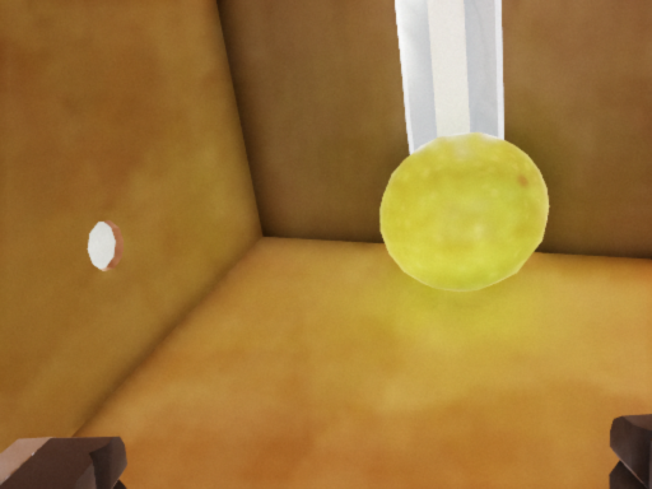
Would you say the round fruit at <485, 190> lies more than 0.3m from where the camera is?
no
For this image, determine the depth of point <1, 422>. Measure in m.
around 0.147m
need distance the round fruit at <485, 190> to point <1, 422>
Measure in m.
around 0.148m
